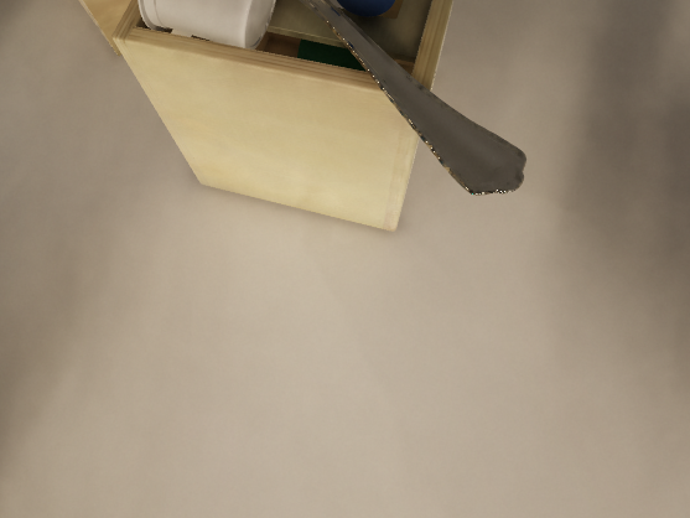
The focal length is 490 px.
farther from camera (the point at (621, 162) vs the metal spoon at (466, 143)): The point at (621, 162).
farther target (the point at (532, 492), the point at (613, 233)): The point at (613, 233).
measured distance the metal spoon at (466, 143) to the point at (131, 460): 25 centimetres.
estimated depth of the point at (124, 350): 30 centimetres.
the point at (131, 460) depth: 28 centimetres.
